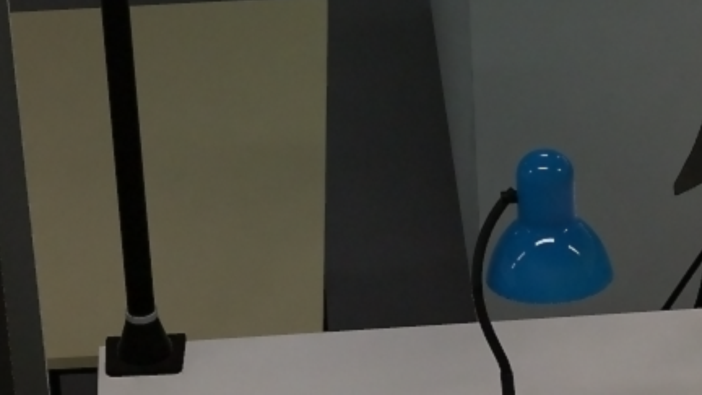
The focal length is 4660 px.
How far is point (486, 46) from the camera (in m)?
5.527
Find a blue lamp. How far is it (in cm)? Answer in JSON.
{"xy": [556, 260], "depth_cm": 416.1}
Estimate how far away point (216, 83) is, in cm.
514.8
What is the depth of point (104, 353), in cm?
454.7
